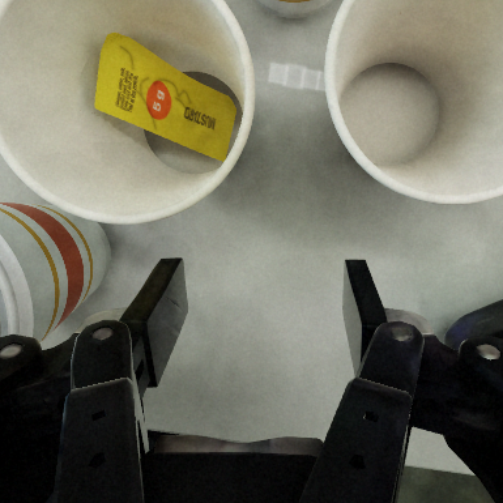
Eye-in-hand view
* **the mustard packet at pixel (141, 97) range from camera:** 20.1 centimeters
* **the mustard packet at pixel (141, 97) longest dimension:** 7.4 centimeters
* **the paper cup at pixel (421, 110) depth estimate:** 24.7 centimeters
